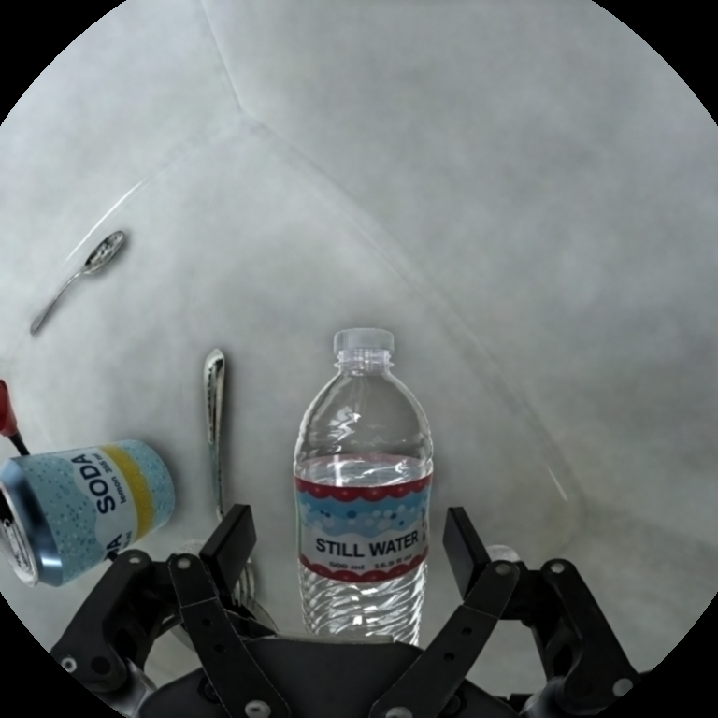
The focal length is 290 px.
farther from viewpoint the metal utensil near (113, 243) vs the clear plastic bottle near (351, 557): the metal utensil
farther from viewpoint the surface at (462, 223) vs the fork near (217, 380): the fork near (217, 380)
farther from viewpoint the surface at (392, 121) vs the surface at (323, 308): the surface at (323, 308)
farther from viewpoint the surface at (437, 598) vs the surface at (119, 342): the surface at (119, 342)
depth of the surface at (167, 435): 16.9 cm
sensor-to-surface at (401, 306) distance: 17.0 cm
